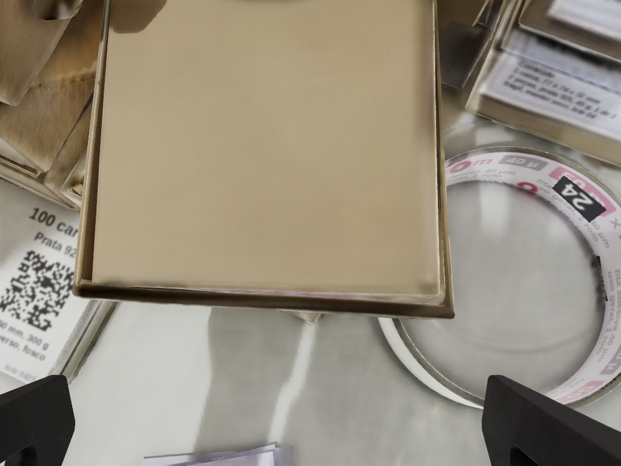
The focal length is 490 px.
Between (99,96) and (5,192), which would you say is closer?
(99,96)

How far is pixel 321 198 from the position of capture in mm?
104

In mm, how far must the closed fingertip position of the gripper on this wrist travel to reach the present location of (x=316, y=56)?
77

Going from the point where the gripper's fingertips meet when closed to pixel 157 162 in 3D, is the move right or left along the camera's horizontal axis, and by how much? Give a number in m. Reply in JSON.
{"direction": "left", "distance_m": 0.026}

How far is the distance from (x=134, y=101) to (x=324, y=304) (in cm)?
6.2

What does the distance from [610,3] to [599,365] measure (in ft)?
0.334

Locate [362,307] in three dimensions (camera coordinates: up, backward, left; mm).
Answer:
(-15, -100, -11)

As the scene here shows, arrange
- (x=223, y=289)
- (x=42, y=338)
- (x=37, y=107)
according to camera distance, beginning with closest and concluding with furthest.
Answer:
(x=223, y=289) → (x=37, y=107) → (x=42, y=338)

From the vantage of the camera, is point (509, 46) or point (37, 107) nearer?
point (37, 107)

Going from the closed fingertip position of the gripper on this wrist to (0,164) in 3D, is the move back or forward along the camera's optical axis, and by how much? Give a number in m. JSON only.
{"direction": "forward", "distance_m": 0.034}

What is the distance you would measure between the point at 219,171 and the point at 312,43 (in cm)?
3.7

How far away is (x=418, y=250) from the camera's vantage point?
10.1cm

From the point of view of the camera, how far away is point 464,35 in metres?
0.159

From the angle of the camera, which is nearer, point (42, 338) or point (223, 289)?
point (223, 289)

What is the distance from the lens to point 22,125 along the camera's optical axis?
4.86 inches

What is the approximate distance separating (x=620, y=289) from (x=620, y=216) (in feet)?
0.078

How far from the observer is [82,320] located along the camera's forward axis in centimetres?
15.2

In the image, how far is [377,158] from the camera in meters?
0.106

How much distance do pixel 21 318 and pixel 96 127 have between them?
73 millimetres

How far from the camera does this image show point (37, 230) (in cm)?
15.6

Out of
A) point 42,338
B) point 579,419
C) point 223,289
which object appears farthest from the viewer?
point 42,338

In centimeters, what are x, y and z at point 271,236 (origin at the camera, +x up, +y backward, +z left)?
(-0.1, -10.3, 0.8)

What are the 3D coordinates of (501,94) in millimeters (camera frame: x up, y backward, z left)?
(46, -166, -64)

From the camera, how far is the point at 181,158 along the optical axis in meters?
0.108

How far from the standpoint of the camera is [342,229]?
0.336 feet

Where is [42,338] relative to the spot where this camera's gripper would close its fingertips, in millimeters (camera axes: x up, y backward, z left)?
(4, -40, 73)

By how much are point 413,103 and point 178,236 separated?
5.9cm
